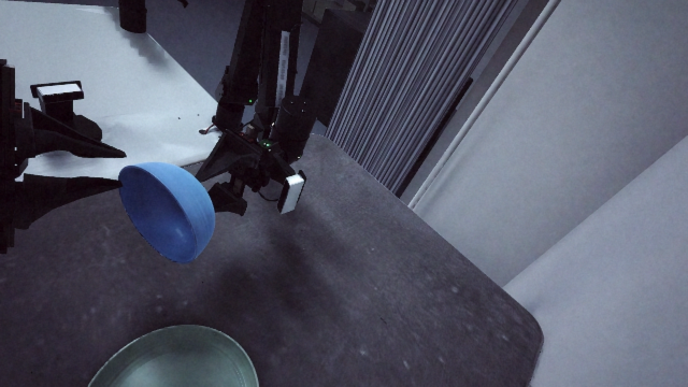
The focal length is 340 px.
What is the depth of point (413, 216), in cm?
87.7
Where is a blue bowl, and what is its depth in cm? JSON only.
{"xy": [148, 187], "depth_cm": 44.8}
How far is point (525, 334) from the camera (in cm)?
72.4
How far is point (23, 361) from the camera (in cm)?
40.6
